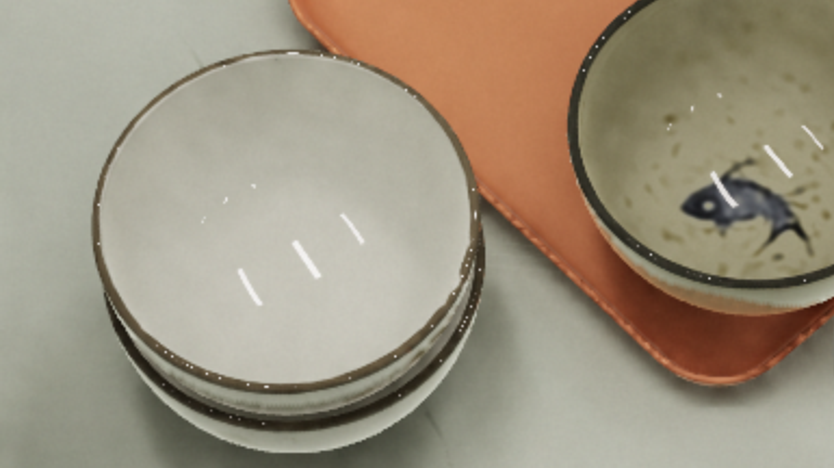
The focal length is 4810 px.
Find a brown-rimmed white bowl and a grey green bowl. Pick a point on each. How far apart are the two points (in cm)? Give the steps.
Brown-rimmed white bowl: pixel (252, 243), depth ≈ 147.8 cm
Grey green bowl: pixel (767, 94), depth ≈ 152.8 cm
Offset across the image ≈ 16.6 cm
Depth offset = 152.8 − 147.8 = 5.0 cm
Straight-line distance = √(offset across the image² + depth offset²) = √(16.6² + 5.0²) = 17.3 cm
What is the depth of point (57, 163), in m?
1.532
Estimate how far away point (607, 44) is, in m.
1.489
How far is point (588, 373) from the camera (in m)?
1.495
